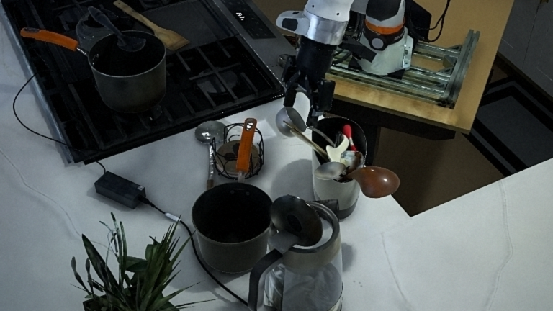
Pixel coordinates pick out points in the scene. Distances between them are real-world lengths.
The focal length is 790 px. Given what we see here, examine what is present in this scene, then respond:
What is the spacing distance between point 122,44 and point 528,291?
1.099 meters

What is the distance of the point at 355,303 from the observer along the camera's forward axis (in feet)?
5.199

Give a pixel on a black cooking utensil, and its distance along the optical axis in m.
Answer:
[138,44], 1.845 m

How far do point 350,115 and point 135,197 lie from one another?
2.878ft

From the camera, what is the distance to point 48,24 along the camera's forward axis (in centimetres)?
233.2

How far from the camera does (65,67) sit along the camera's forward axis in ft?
6.882

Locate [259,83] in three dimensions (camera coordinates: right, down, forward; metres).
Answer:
(-0.046, -0.196, 2.131)

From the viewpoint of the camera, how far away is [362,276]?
1.632 metres

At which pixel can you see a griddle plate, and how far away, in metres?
(205, 20), 2.267 metres

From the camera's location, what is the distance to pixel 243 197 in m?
1.694

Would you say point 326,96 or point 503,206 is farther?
point 503,206

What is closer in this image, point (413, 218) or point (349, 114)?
point (413, 218)

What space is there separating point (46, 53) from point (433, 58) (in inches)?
46.02

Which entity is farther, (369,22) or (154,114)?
(369,22)

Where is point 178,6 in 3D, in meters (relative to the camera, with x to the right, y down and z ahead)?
(-0.287, -0.440, 2.318)

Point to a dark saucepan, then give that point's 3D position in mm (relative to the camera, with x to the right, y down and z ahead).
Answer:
(129,82), at (-350, -174, 1871)

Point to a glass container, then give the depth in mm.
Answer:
(289, 260), 1391 mm

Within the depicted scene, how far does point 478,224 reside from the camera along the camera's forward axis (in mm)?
1731

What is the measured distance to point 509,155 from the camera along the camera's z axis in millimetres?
3188

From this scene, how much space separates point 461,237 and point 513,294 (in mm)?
172

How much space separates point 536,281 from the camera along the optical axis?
1619mm

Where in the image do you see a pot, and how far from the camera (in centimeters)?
(225,209), 171.4 centimeters

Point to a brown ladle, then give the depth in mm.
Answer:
[387, 180], 1545 mm
